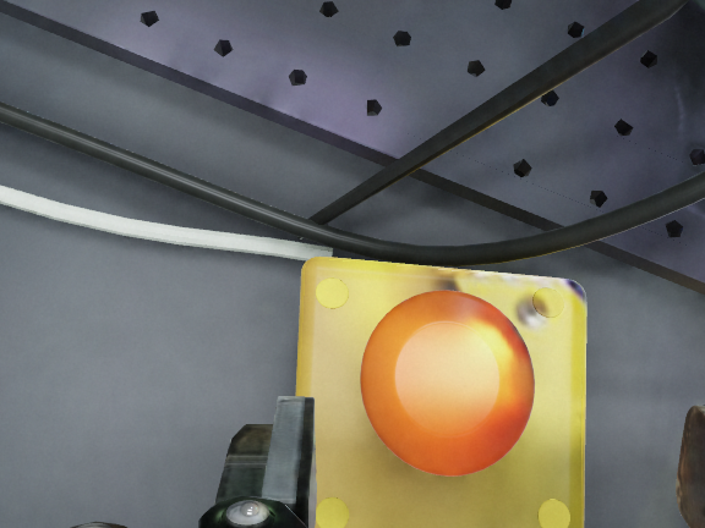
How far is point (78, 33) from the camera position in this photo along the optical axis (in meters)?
0.286

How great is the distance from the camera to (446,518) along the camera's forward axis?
218mm

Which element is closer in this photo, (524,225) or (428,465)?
(428,465)

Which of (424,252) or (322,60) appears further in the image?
(322,60)

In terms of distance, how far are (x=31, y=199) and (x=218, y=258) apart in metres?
0.060

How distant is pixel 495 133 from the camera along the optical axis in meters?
0.281

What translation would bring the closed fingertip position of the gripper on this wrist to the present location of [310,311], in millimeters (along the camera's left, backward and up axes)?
(37, -59, 20)

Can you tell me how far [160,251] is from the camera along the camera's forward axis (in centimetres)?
28.2

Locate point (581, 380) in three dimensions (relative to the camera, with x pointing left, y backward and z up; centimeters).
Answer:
(-5.8, -22.6, -3.0)

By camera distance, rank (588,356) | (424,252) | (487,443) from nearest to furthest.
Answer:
(487,443) → (424,252) → (588,356)

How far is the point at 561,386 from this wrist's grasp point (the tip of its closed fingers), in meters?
0.062

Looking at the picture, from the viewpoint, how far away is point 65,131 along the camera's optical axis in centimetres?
27.3

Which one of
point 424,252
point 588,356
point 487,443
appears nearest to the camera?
point 487,443

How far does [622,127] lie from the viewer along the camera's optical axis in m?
0.289

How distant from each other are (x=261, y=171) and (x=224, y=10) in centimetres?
5.2

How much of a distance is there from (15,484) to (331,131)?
14.2cm

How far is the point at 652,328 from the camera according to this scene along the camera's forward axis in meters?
0.281

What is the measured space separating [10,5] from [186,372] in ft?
0.423

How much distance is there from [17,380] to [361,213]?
0.117 meters

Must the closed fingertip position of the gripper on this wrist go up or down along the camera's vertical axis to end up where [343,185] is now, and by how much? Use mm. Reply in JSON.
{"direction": "up", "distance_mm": 57}

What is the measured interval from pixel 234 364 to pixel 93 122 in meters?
0.091

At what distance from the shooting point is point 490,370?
0.613ft

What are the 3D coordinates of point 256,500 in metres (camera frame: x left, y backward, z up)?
(0.013, -0.118, -0.031)

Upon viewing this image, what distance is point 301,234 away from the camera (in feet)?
0.882

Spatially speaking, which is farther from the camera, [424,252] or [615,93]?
[615,93]

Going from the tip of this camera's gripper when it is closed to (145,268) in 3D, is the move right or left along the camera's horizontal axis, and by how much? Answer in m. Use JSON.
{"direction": "left", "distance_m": 0.091}

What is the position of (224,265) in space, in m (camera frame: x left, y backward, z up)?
(0.040, -0.282, -0.001)
